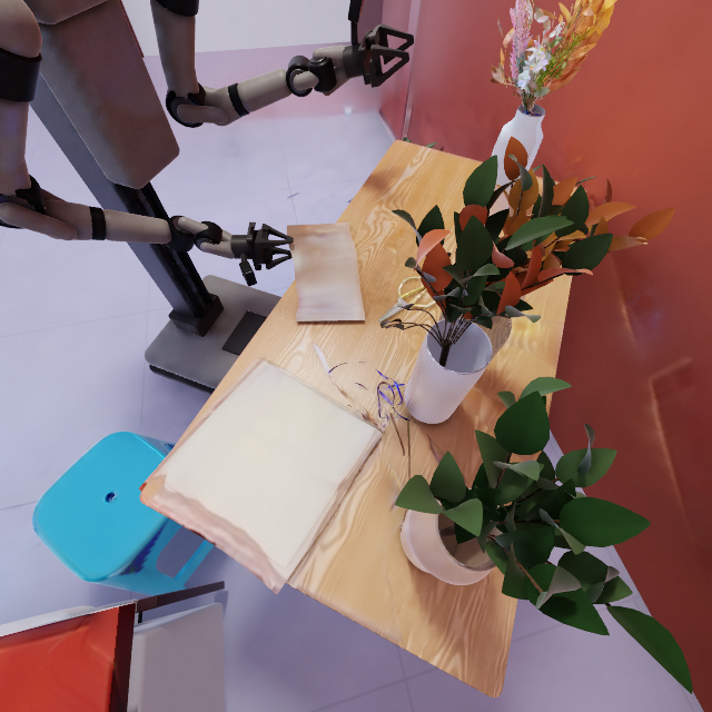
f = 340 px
- Give the depth of the wrapping paper sheet at [169, 492] relative to the camera.
[A] 22.1 inches
[B] 14.4 inches
[C] 9.3 inches
- [A]
- How far back from the lens is the dark green leafy branches at [570, 517]?
[A] 15.7 inches
[B] 9.2 inches
- [B]
- How far is the spot at pixel [236, 91] from the flower bouquet at [541, 66]?
[A] 25.7 inches
[B] 13.9 inches
[C] 47.5 inches
- [A]
- which of the spot at pixel [319, 89] and the flower bouquet at [541, 66] does the camera see from farther away
[A] the spot at pixel [319, 89]
[B] the flower bouquet at [541, 66]
- [A]
